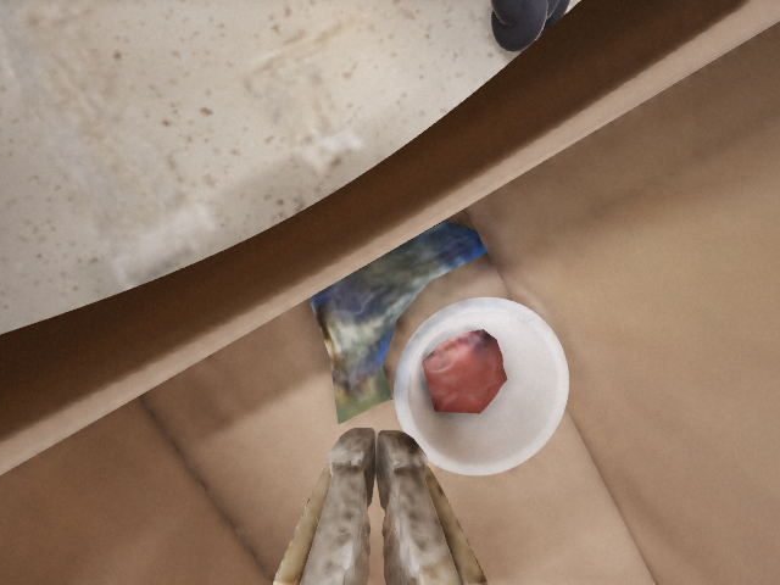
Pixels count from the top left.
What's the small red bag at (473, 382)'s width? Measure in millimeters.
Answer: 70 millimeters
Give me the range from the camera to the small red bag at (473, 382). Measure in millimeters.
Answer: 237 millimeters
